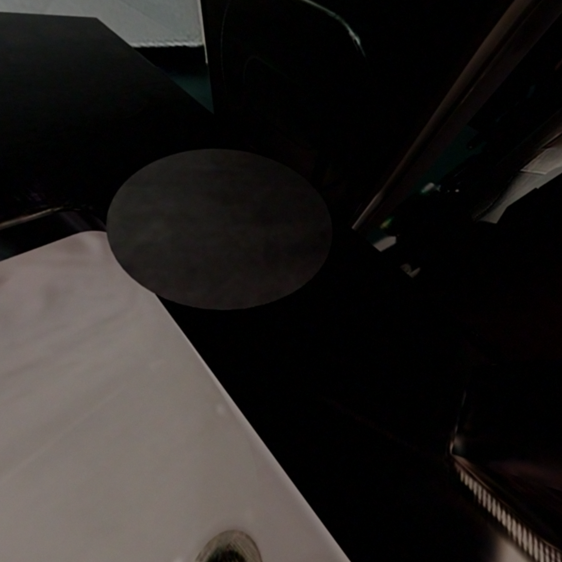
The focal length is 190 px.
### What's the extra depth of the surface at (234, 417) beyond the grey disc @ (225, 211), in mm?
117 millimeters

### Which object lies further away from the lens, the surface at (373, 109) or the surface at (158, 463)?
the surface at (373, 109)

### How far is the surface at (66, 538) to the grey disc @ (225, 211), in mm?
252 millimeters

